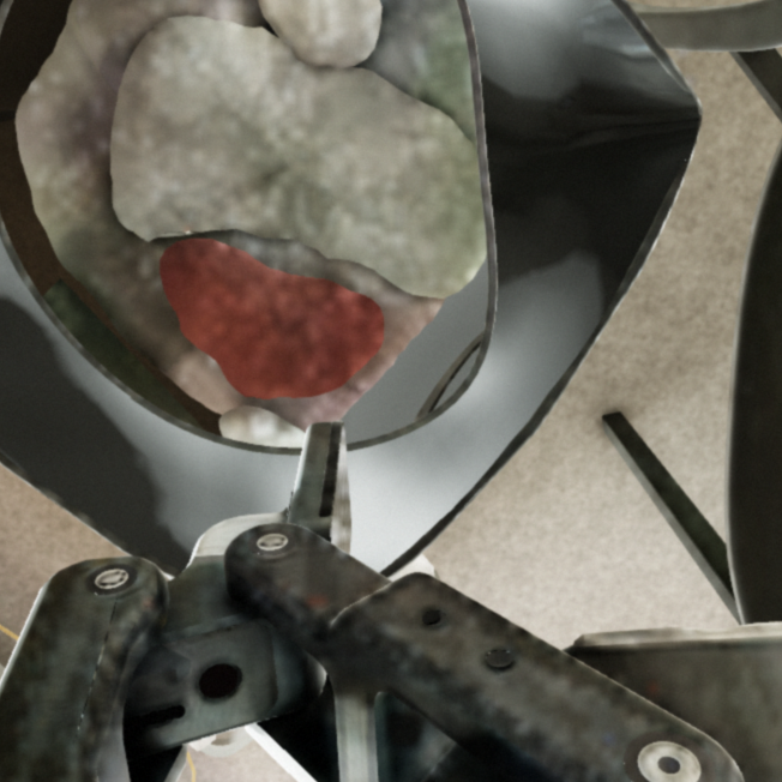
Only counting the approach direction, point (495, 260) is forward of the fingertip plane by 8in.
